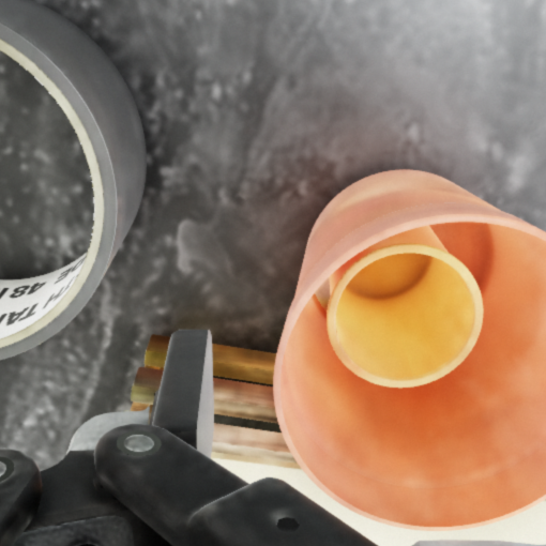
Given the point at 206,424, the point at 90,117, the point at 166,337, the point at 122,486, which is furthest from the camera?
the point at 166,337

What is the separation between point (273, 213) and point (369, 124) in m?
0.038

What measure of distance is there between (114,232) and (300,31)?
3.12 inches

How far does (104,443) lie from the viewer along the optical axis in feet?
0.372

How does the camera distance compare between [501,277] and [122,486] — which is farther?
[501,277]

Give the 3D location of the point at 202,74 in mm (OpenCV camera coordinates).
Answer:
(-19, -55, 239)

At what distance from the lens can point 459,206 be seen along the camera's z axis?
17.6 centimetres

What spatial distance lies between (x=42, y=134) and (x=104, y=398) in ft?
0.281

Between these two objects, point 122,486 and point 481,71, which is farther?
point 481,71

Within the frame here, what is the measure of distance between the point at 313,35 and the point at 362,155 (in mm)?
36

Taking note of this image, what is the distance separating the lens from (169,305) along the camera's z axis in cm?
26.3

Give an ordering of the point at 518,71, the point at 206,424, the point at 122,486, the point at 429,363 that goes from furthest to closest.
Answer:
the point at 518,71
the point at 429,363
the point at 206,424
the point at 122,486

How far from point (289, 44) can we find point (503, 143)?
0.068 m

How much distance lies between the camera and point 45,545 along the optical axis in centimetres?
10.9

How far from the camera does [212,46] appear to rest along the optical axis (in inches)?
9.32

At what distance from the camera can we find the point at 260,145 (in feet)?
0.807

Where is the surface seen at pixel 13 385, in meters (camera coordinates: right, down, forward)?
(-0.083, 0.036, 0.272)

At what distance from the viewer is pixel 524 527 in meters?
0.219

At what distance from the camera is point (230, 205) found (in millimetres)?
252

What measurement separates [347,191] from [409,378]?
5.9 cm

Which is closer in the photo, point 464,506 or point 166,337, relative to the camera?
point 464,506

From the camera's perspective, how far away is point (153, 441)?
11.4cm

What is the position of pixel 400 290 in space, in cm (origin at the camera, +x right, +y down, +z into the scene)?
(3.9, 0.5, 25.6)
